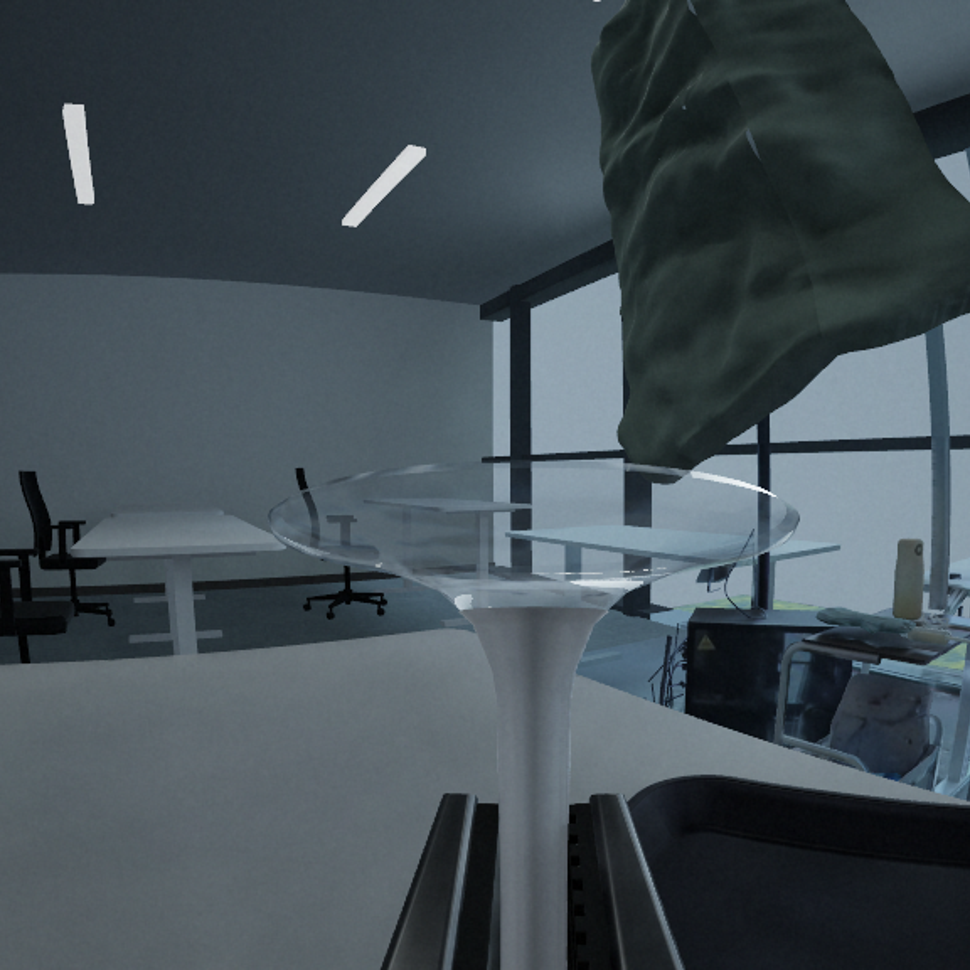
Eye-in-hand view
[request] tool tip to the green cloth located at (x=836, y=127), in tool frame
(Unit: cm)
[reply] right: 10.0 centimeters; up: 15.3 centimeters; forward: 12.8 centimeters
